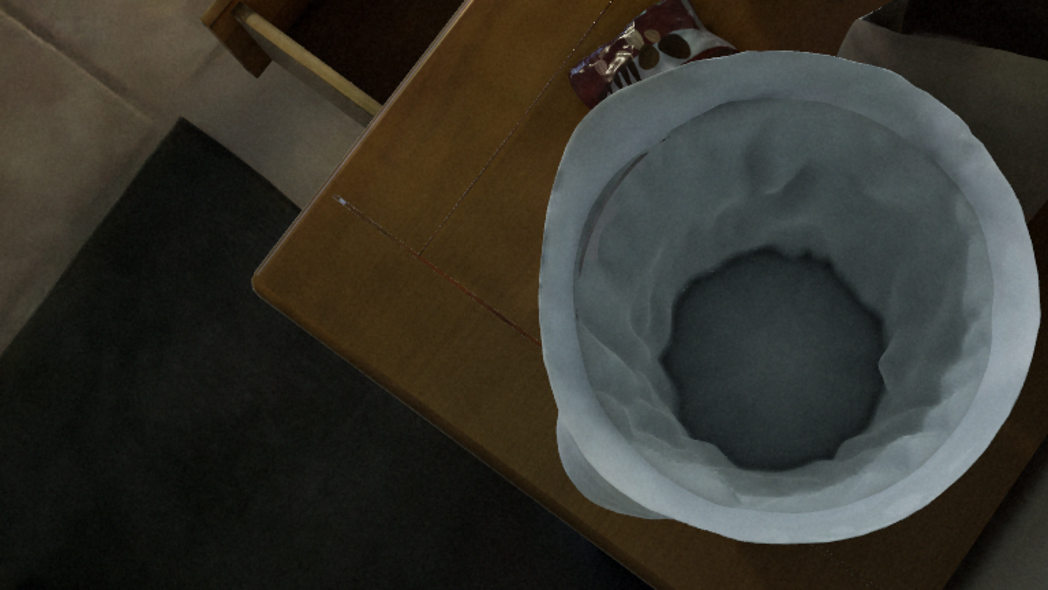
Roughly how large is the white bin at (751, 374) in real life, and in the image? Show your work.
Actual span ≈ 24.0 cm
Edges: (539, 297), (1039, 297)
Span in the image = 1039 - 539 = 500 px
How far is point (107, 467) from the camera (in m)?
1.964
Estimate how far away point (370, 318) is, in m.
1.125
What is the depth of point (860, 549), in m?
1.093
